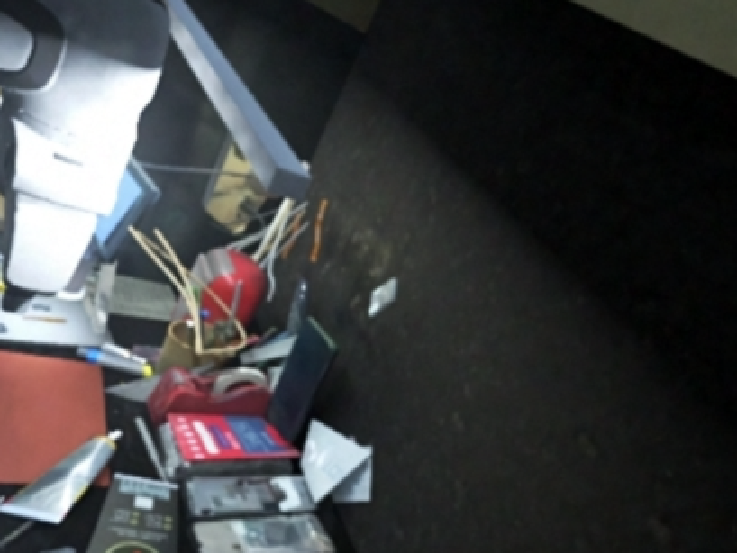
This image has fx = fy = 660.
1. Find the depth of the silver glue tube at <35, 503>. In mm, please. Spell it out.
Eight hundred eighty-nine millimetres.
2. Please identify which of the red blue packet at <253, 438> and the point at <500, 352> is nearest the camera.
The point at <500, 352>.
3. I'm checking: the point at <500, 269> further than 1100 millimetres from the camera?
No.
4. is the point at <600, 398> more distant from the lens than the point at <137, 125>
No.
5. For this image, determine the depth of the point at <132, 420>. In mm, please. Spell it out.
One thousand ninety-one millimetres.
